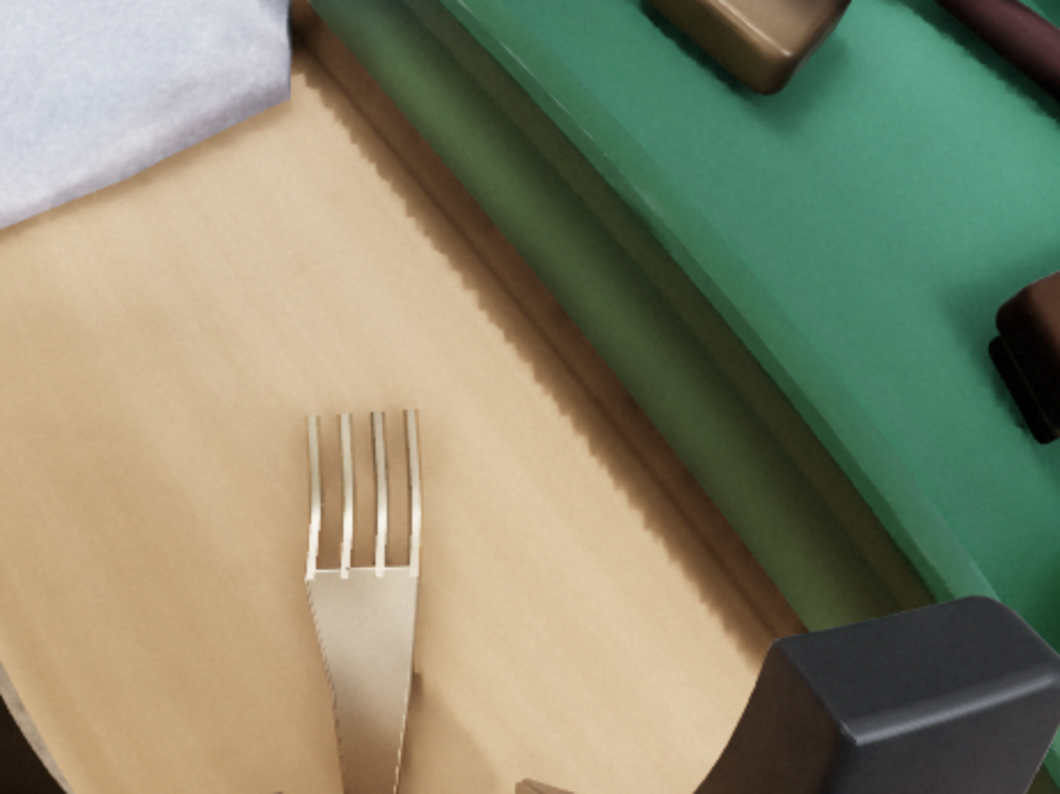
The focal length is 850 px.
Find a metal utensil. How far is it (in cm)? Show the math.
Pixel: (358, 639)
Endpoints: (311, 613), (416, 613)
Apparent size = 416 - 311 = 105 px
Physical size: about 2.1 cm
Depth = focal length * physical size / apparent size = 850 * 2.1 / 105 = 17.0 cm
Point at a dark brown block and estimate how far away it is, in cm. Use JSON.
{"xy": [1047, 346], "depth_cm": 16.8}
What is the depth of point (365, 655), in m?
0.155
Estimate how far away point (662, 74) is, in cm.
22.4
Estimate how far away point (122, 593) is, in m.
0.163
